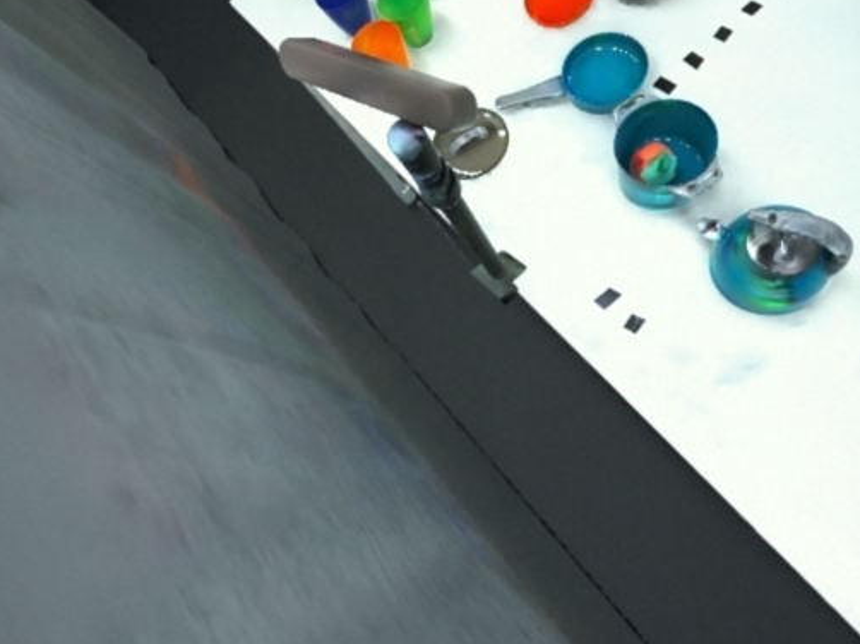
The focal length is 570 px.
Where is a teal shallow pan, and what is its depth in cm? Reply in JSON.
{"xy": [624, 59], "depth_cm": 78.2}
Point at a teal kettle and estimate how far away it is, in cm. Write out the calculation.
Pixel: (746, 288)
Endpoints: (768, 205), (790, 313)
Span in the image = sqrt((790 - 768)^2 + (313 - 205)^2) = 110 px
Physical span ≈ 12.0 cm
Depth = focal length * physical span / span in the image = 570 * 12.0 / 110 = 62.2 cm
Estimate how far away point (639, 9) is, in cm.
80.0
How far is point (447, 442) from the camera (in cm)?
116.3
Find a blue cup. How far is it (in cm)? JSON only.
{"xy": [353, 5], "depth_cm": 85.8}
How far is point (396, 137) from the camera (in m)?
0.395
